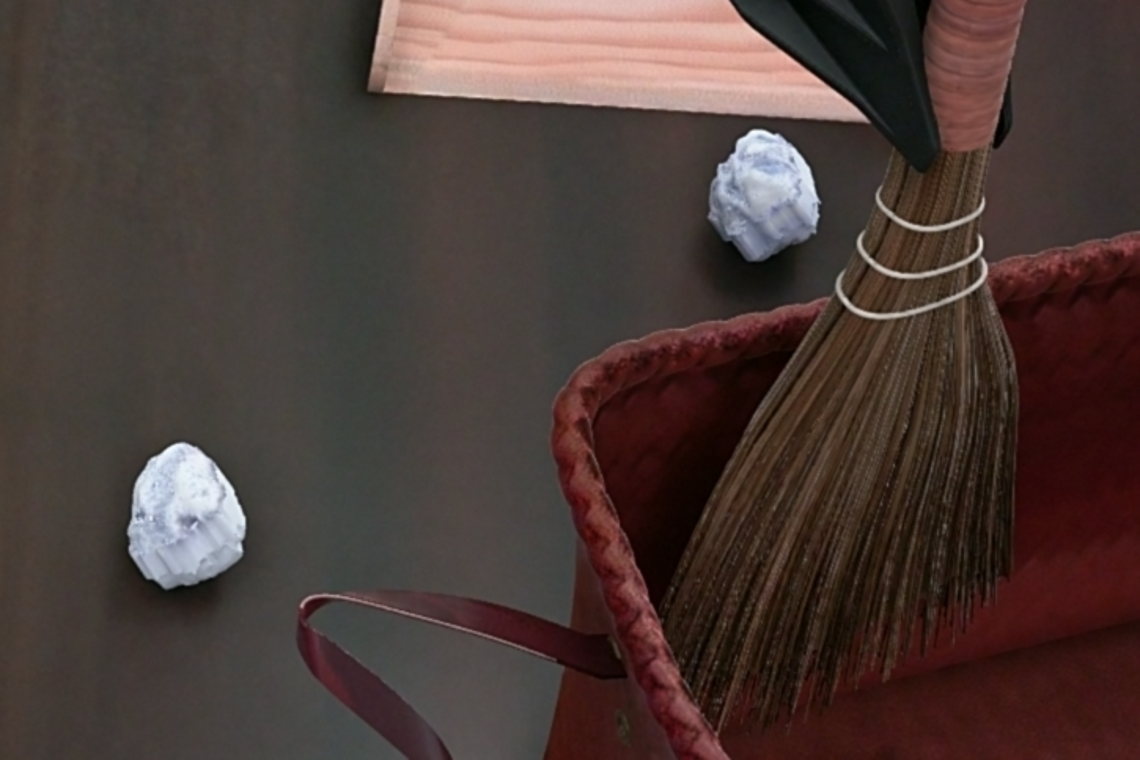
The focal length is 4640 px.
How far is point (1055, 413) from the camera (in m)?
1.505
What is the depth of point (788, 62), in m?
1.770
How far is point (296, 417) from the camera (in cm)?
163.5
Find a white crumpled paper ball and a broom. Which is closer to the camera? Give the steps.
White crumpled paper ball: at (777, 197), depth ≈ 167.2 cm
Broom: at (771, 579), depth ≈ 142.7 cm
Compare the depths: 142.7 < 167.2
Closer: broom
